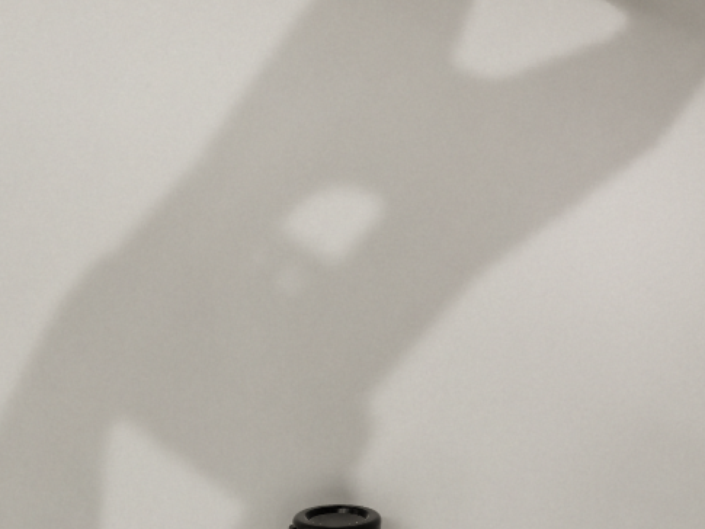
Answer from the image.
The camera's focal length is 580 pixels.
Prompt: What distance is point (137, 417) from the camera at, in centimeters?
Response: About 10.9cm.

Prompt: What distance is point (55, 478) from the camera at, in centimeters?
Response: About 10.7cm.

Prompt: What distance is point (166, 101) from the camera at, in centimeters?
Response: About 11.8cm.

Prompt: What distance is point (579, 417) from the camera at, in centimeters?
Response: About 10.8cm.

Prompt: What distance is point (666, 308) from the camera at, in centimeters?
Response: About 11.1cm.

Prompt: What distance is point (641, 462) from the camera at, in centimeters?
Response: About 10.6cm.

